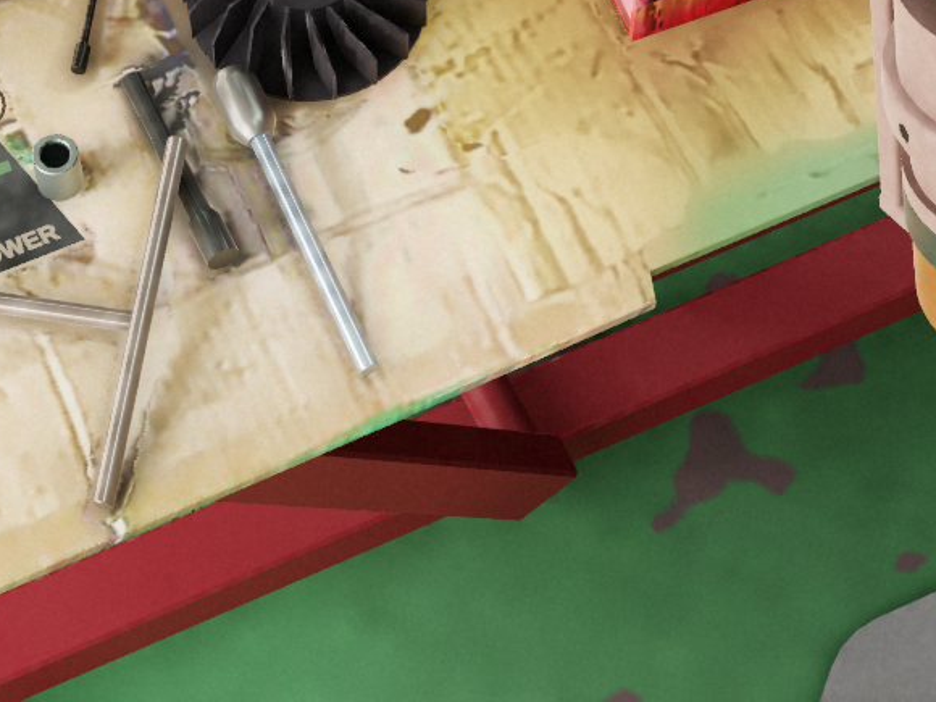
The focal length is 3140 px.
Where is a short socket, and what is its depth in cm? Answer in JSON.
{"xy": [57, 163], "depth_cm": 153.5}
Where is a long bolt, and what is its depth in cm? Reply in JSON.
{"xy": [83, 50], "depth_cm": 158.4}
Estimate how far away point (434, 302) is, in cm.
152.8
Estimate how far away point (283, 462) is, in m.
1.49
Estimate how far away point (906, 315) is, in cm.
225.1
